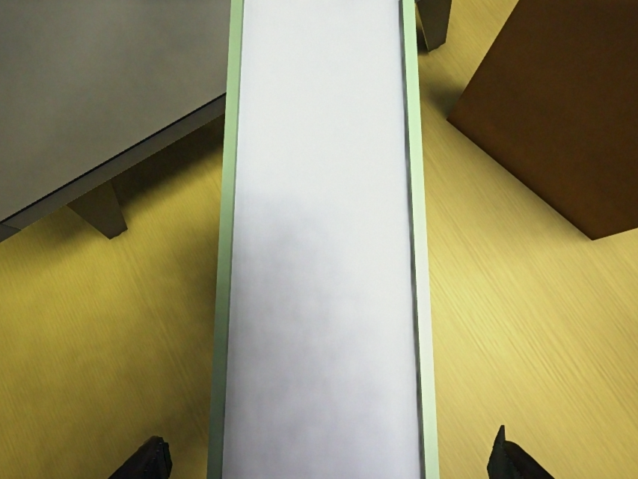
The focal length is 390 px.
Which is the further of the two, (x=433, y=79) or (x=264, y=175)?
(x=433, y=79)

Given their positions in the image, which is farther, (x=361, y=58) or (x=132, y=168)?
(x=132, y=168)

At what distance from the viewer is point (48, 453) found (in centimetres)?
31.9

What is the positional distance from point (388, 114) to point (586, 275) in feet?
1.114

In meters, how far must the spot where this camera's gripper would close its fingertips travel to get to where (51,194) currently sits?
0.219

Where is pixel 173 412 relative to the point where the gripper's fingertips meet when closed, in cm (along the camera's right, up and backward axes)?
(-12.4, -9.3, -23.1)

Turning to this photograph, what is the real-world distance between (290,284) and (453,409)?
300 millimetres

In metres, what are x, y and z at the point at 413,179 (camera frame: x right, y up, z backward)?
(0.019, 0.012, -0.079)

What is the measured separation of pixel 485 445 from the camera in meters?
0.318

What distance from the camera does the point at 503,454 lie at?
0.087 m

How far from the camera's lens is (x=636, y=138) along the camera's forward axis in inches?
9.62

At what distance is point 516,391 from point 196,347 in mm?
268

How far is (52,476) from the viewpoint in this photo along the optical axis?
31.6 cm

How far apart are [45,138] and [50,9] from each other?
0.069 meters

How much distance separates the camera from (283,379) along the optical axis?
0.074 m

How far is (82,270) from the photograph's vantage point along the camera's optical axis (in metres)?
0.348

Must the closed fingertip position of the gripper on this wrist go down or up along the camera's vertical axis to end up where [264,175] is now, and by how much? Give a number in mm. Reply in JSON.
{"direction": "up", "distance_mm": 65}

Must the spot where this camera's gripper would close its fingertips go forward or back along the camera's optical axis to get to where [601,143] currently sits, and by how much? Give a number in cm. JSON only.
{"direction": "forward", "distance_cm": 17.1}

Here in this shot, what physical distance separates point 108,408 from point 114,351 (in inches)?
1.82

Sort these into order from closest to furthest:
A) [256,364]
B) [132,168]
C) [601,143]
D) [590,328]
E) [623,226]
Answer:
[256,364]
[601,143]
[623,226]
[590,328]
[132,168]

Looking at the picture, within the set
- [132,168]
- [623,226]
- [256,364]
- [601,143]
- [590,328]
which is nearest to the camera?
[256,364]

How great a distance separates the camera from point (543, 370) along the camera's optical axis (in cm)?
32.8

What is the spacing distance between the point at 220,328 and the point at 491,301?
0.314m

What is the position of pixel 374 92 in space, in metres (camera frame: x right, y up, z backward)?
(0.012, 0.032, -0.085)

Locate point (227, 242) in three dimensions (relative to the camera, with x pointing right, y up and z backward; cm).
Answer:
(-1.8, -0.1, -7.7)

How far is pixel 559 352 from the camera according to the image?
331mm

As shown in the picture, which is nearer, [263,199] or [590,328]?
[263,199]
